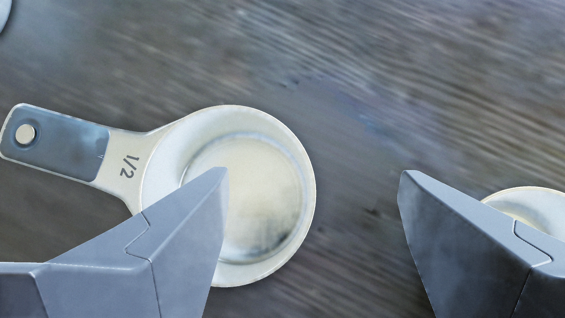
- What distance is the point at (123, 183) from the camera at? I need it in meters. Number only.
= 0.156
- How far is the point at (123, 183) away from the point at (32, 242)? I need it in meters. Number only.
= 0.078
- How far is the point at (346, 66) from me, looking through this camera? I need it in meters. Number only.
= 0.191
